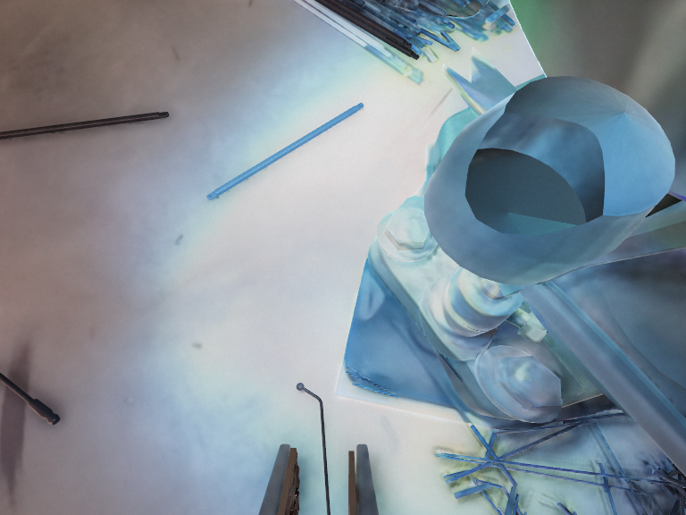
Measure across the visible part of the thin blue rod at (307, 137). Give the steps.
Real span ≈ 9.7 cm
Edge pixels: (207, 198), (363, 104)
Apparent span = √((363 − 207)² + (198 − 104)²) = 182 px
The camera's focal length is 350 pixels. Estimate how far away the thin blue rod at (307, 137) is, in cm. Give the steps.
Distance from the camera = focal length × real span / apparent span = 350 × 9.7 / 182 = 18.7 cm
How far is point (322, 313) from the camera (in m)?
0.156
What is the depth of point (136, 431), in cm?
14.0
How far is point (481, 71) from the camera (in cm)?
16.9
